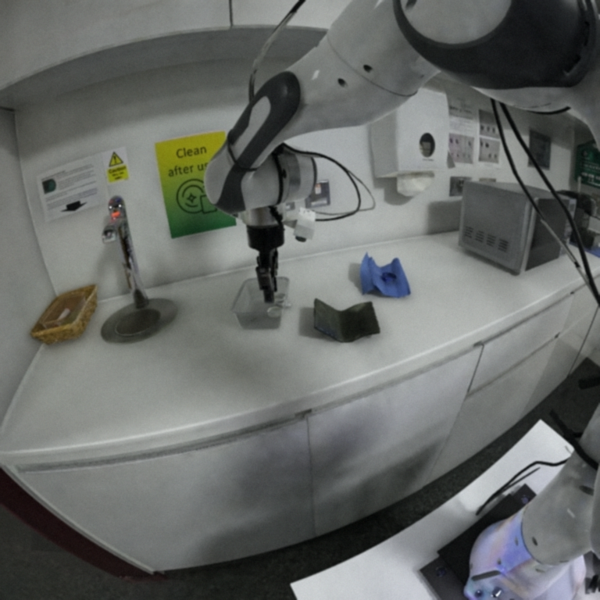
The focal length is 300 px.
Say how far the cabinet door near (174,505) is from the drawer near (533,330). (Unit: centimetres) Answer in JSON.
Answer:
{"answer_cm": 104.5}
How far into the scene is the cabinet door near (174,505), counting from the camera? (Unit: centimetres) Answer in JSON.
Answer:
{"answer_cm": 49.9}
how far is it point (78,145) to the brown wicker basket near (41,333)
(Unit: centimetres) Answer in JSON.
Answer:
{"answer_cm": 51.3}
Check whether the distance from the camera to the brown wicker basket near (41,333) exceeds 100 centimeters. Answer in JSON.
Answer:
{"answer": false}
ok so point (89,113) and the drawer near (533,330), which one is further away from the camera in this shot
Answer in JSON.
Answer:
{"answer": "drawer near (533,330)"}
